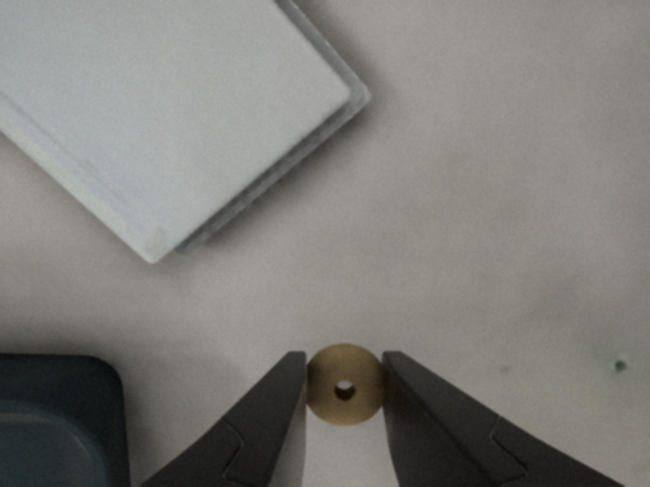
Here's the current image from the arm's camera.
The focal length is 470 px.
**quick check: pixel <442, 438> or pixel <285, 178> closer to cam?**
pixel <442, 438>

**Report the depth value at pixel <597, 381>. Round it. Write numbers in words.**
fifteen centimetres

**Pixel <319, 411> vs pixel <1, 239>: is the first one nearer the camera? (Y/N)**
Y

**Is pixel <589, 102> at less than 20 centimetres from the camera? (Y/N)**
Y

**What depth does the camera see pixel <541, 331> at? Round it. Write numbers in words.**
fourteen centimetres

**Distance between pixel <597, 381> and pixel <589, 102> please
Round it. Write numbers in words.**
nine centimetres

